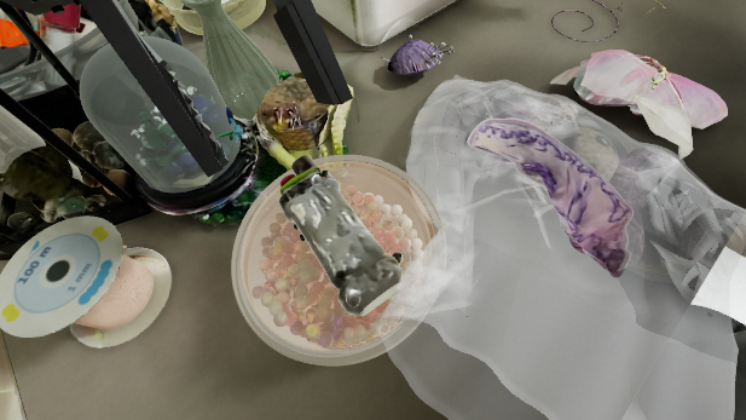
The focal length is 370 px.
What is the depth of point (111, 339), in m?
0.236
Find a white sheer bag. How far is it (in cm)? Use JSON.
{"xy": [551, 234], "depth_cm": 19.4}
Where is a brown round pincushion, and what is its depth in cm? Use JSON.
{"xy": [293, 132], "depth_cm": 27.6}
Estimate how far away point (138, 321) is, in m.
0.242
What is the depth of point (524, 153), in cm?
23.9
